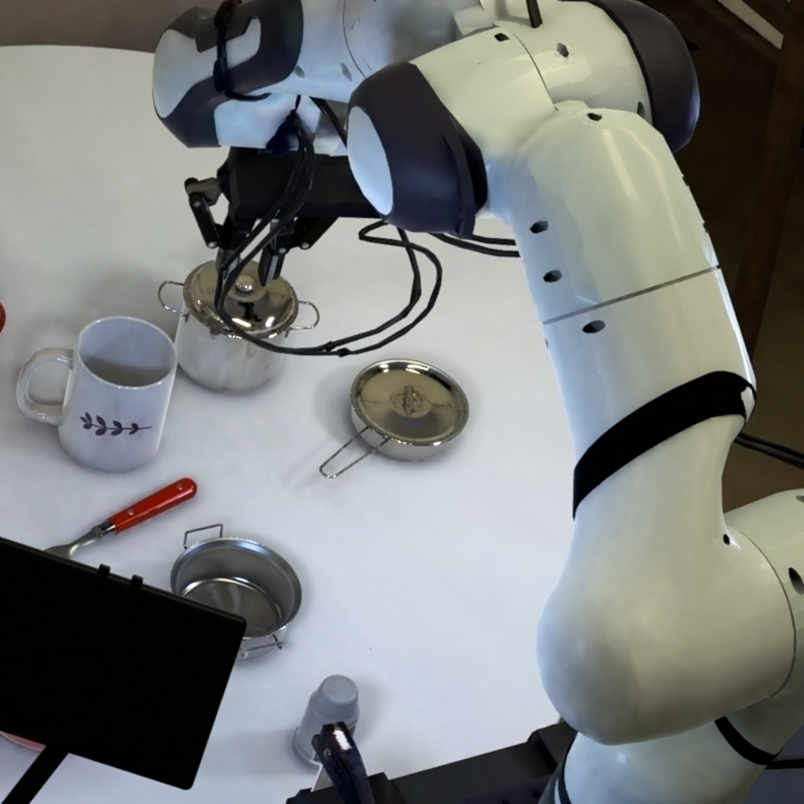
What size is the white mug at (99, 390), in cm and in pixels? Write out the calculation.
True span ≈ 11.9 cm
Edges: (20, 372), (167, 406)
Span in pixels = √((167 - 20)² + (406 - 372)²) = 151 px
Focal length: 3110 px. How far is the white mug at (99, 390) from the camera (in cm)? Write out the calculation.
Distance from the camera = focal length × true span / span in pixels = 3110 × 11.9 / 151 = 245.1 cm
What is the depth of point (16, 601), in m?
1.614
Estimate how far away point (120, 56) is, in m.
2.843
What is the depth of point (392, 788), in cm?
214.5
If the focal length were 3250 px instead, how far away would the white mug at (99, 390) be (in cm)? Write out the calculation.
Distance from the camera = focal length × true span / span in pixels = 3250 × 11.9 / 151 = 256.1 cm
